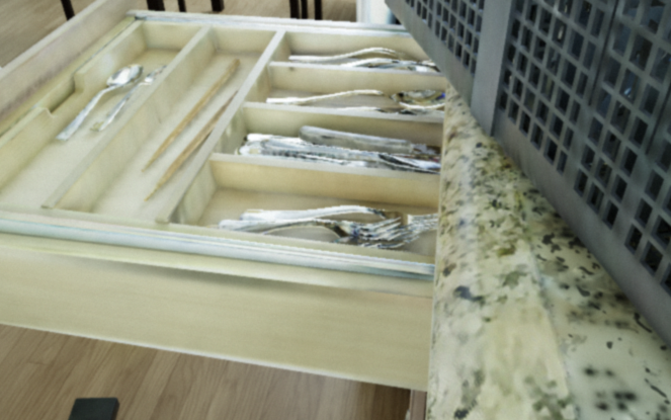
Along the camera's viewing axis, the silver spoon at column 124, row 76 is 700 mm out.
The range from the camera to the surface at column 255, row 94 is 620 mm.
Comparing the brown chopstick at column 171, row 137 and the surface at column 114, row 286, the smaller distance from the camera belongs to the surface at column 114, row 286.
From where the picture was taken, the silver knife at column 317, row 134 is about 561 mm away.
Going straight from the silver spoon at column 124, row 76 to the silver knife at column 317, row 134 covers 285 mm.
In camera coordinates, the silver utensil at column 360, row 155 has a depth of 543 mm.
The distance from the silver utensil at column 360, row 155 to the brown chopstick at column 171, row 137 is 193 mm.
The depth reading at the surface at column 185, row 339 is 467 mm.
